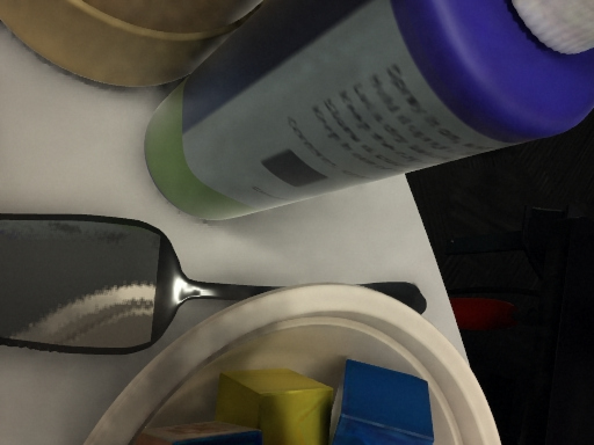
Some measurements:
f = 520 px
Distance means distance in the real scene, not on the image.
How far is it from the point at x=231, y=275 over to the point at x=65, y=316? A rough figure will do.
6 centimeters
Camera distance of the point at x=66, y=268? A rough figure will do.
16 centimeters
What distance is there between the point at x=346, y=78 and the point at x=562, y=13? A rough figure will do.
3 centimeters
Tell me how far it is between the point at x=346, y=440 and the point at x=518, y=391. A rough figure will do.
145 centimeters
